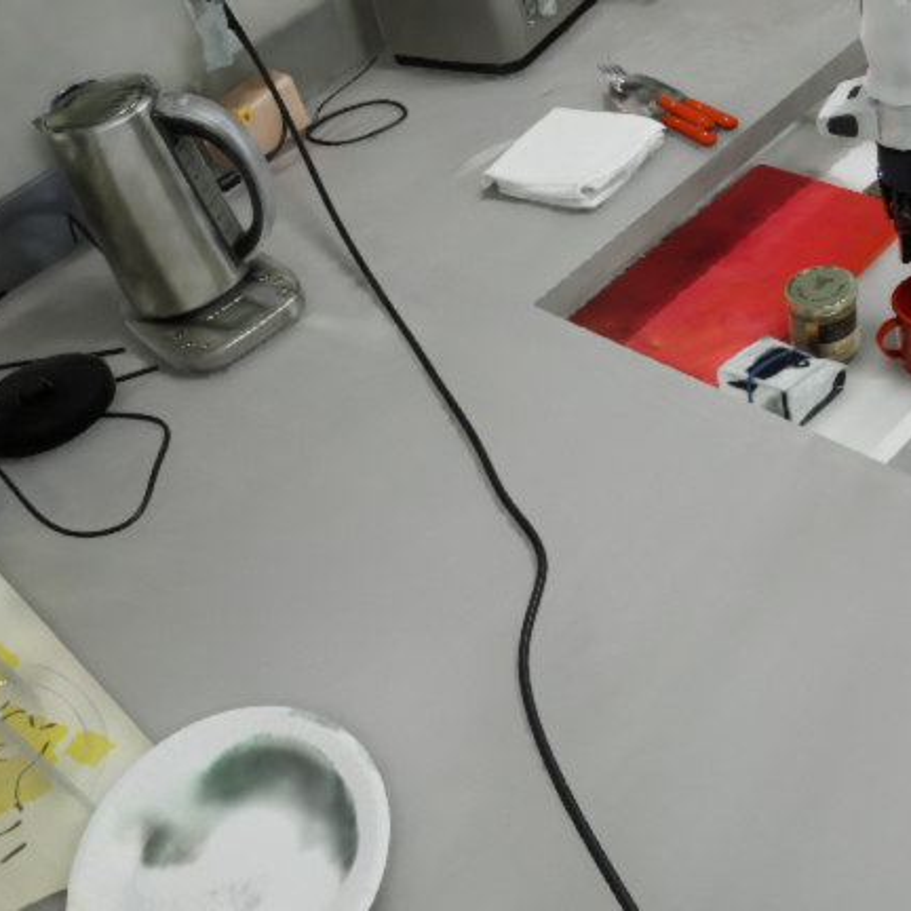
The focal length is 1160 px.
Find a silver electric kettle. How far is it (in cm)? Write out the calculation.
Pixel: (119, 154)
Opposite edges: (115, 75), (229, 292)
Size in the image = √((229 - 115)² + (292 - 75)²) = 245 px
Actual size ≈ 24.9 cm
Depth = focal length × actual size / size in the image = 1160 × 24.9 / 245 = 117.9 cm
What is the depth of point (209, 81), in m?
1.56
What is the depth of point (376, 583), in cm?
96.9
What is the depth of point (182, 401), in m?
1.22
